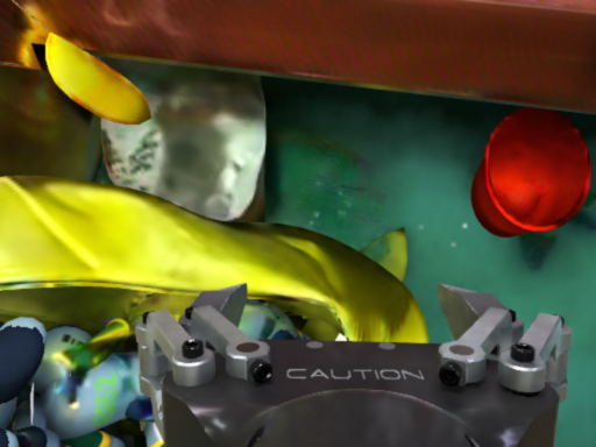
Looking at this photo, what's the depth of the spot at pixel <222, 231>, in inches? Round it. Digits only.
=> 23
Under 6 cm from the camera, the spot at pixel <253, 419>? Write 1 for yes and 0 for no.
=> 0
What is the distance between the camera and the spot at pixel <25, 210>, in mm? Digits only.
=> 529
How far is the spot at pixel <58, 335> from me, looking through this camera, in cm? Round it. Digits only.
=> 55
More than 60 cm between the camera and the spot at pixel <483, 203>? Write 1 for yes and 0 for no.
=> 1
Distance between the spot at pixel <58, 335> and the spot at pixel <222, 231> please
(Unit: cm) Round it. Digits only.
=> 22
